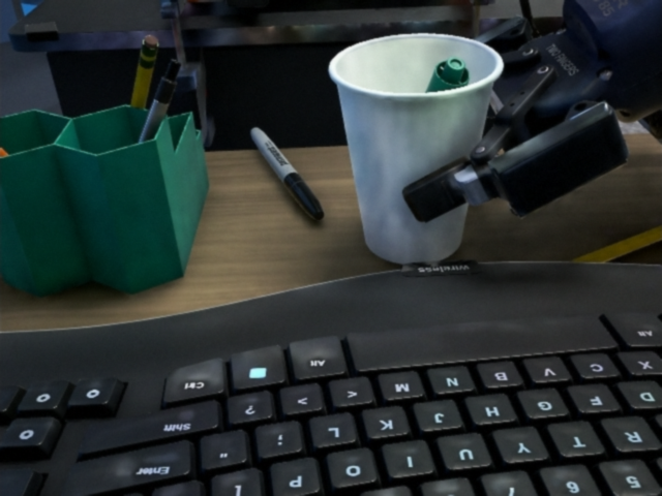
The camera depth at the yellow pencil at x=628, y=243 is four hundred six millimetres.
The marker at x=275, y=157 has a depth from the camera of five hundred two millimetres.
Of the surface at x=553, y=211 and the green pen holder at x=140, y=236, the one in front from the camera's view is the green pen holder at x=140, y=236.
The nearer to the camera, of the surface at x=536, y=155 and the surface at x=259, y=229, is the surface at x=536, y=155.
The surface at x=571, y=343 lies at roughly two hundred ninety-three millimetres from the camera.
